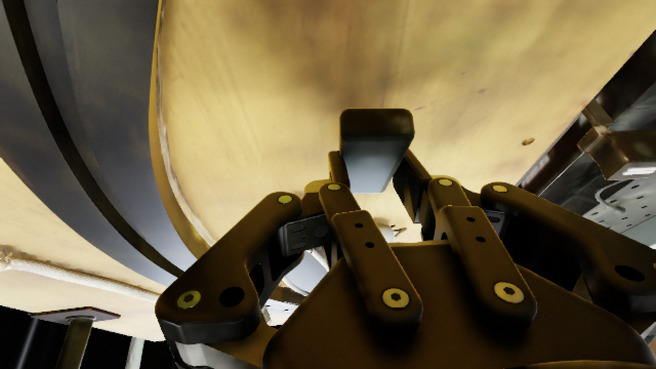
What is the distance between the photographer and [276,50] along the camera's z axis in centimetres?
15.1

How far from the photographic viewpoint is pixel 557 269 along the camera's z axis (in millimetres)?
109

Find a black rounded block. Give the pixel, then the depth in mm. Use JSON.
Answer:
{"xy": [373, 160], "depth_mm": 148}

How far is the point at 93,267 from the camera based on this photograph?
33.9 centimetres

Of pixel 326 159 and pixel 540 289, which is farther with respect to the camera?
pixel 326 159

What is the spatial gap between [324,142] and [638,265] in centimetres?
16.2

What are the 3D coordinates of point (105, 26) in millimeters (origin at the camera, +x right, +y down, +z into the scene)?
(-71, -51, 102)

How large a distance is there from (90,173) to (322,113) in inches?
5.43

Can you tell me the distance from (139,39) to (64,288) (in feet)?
1.359

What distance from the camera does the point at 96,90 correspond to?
0.121 meters

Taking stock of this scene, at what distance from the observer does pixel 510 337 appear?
68 mm

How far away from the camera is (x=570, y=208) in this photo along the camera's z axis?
0.324 m

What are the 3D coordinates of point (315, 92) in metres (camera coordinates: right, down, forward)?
(-0.007, -0.051, 0.176)

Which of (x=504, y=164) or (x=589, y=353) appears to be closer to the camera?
(x=589, y=353)

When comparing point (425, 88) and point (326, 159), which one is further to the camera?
point (326, 159)

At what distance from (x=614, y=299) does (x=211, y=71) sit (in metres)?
0.172

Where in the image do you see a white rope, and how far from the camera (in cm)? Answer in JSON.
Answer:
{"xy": [41, 265], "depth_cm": 30.3}

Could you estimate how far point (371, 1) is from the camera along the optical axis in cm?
13.7

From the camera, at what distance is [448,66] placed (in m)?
0.172
